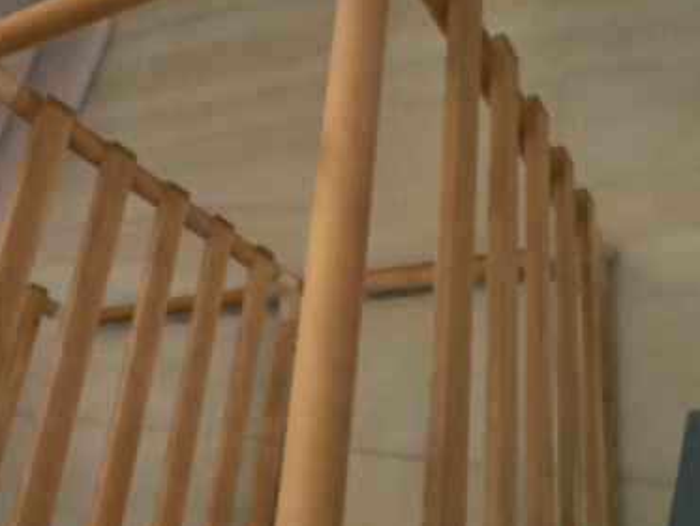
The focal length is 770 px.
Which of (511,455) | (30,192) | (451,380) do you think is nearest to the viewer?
(451,380)

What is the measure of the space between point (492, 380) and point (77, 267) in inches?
10.49

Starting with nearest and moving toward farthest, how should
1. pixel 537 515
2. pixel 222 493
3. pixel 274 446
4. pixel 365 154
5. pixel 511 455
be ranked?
pixel 365 154, pixel 511 455, pixel 537 515, pixel 222 493, pixel 274 446

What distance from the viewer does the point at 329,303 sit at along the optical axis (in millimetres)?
211

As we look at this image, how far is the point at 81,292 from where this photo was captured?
44.7 centimetres

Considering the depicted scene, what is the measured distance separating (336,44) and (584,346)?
26.9 centimetres

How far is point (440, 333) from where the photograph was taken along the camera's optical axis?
0.845ft

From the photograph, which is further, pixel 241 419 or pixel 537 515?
pixel 241 419

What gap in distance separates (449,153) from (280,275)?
361 millimetres

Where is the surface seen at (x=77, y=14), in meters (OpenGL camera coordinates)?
(-0.124, 0.114, -0.349)

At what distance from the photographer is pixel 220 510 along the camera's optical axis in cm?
53.3

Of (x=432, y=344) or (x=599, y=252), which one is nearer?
(x=432, y=344)

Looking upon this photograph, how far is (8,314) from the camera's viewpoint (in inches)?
15.87

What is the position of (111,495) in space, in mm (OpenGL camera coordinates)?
(-139, -135, -451)

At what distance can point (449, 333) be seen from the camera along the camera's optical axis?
0.842 feet

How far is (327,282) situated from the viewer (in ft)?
0.700

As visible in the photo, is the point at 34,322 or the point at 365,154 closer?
the point at 365,154

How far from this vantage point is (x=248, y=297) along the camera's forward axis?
0.589m

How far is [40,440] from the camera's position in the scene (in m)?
0.413

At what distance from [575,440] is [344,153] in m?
0.226

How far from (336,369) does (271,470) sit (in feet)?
1.350

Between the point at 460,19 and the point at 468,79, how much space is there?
25 millimetres

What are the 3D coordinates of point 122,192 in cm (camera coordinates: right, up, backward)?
(-14.3, 4.4, -48.3)
